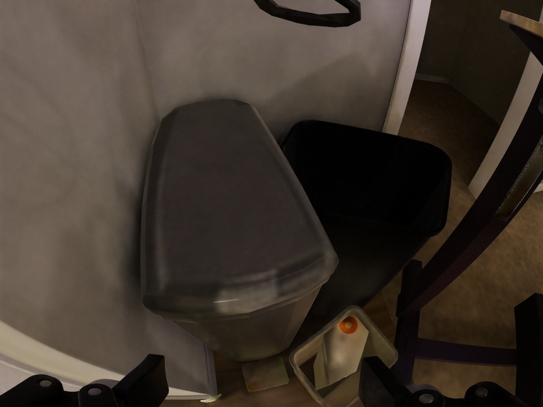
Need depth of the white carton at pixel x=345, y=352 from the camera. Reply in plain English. About 20.5 inches.
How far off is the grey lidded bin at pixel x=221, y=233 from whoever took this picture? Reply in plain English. I'd estimate 12.0 inches.
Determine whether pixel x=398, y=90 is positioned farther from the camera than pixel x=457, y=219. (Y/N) N.
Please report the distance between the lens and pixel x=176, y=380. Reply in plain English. About 15.4 inches.
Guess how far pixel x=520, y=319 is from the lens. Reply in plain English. About 23.1 inches from the camera.
